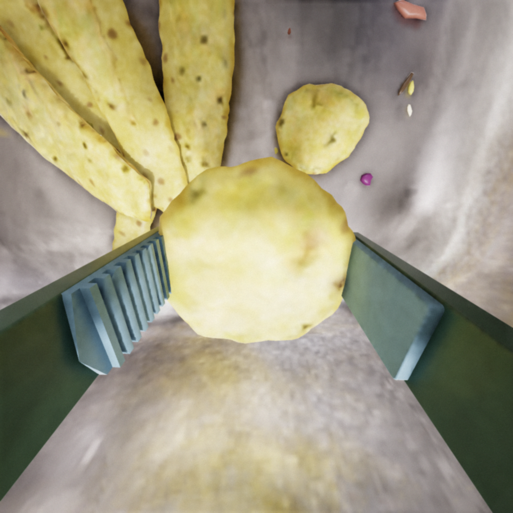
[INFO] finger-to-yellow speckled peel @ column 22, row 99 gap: 20.4 centimeters
